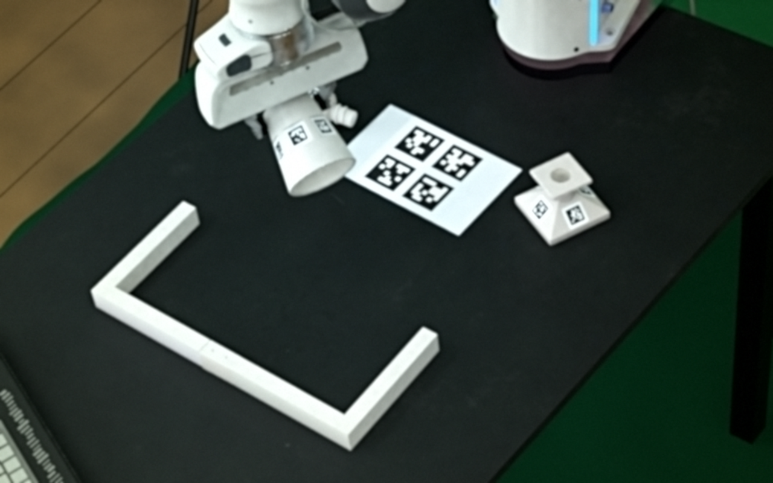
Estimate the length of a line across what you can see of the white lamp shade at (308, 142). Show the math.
True size ~ 7.4 cm
Endpoints: (277, 155), (335, 131)
Apparent size = sqrt((335 - 277)**2 + (155 - 131)**2) = 63 px
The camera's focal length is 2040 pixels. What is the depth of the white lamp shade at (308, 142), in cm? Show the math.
Depth = focal length * true size / apparent size = 2040 * 7.4 / 63 = 239.6 cm
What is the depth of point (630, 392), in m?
3.188
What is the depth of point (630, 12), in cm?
263.3
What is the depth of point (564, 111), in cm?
259.5
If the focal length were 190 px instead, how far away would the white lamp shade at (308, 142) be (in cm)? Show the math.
Depth = focal length * true size / apparent size = 190 * 7.4 / 63 = 22.3 cm
